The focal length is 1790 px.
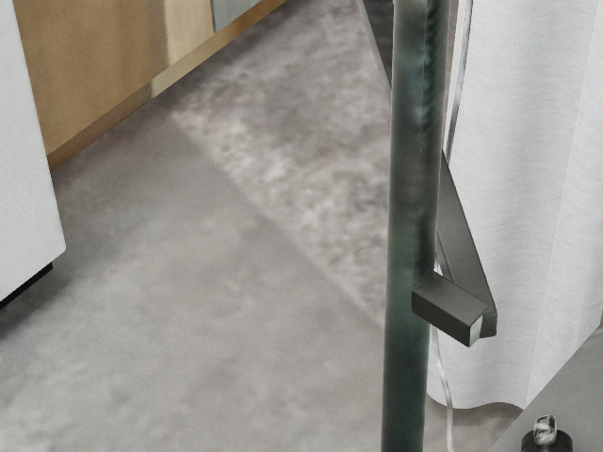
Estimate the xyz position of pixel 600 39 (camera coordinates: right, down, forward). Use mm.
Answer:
(301, -188, 1798)

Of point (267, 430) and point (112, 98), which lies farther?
point (112, 98)

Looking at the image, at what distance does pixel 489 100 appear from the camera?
201.8 centimetres

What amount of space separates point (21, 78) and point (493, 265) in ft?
2.138

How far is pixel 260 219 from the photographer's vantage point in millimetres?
2739

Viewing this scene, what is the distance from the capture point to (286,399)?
2531 millimetres

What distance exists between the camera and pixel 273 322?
2.616m

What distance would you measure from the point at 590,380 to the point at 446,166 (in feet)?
1.443

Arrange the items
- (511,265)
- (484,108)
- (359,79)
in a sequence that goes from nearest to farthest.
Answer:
(484,108), (511,265), (359,79)

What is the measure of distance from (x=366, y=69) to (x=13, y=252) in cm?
72.8

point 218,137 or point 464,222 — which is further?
point 218,137

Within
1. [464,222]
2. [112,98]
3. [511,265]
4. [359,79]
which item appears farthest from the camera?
[359,79]

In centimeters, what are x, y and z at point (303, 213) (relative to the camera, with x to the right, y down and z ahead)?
(0.4, -2.0, 274.3)

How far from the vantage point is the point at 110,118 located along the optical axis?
2.843m

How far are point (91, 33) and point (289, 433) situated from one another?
0.647 metres

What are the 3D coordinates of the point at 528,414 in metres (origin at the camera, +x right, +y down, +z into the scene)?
(0.182, 0.152, 1.438)

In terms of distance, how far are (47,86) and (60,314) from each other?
13.34 inches

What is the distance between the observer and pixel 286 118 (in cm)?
286.9

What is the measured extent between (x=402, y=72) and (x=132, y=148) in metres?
1.986

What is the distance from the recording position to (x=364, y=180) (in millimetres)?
2780

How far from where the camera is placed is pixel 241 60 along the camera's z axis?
9.690ft

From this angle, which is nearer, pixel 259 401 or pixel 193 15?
pixel 259 401

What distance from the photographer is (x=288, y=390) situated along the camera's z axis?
100.02 inches
